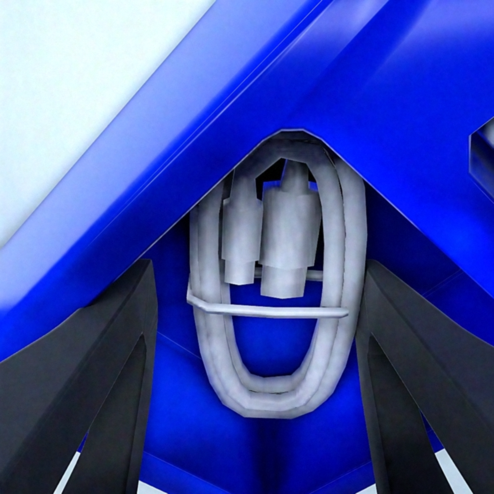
Operator: How far back from the lens is point (209, 6)?
Robot: 9.0 cm
Operator: Can you see if point (158, 39) is left of the fingertips?
Robot: Yes
Operator: How far away is point (67, 30) from the hand's fingertips?
Robot: 5.6 cm
Operator: How much further along its pointing direction must the tool tip go to reach the level of point (158, 39)?
Robot: 0.7 cm
Operator: What's the horizontal offset of point (209, 6) from the tool tip in this view?
Robot: 0.8 cm left
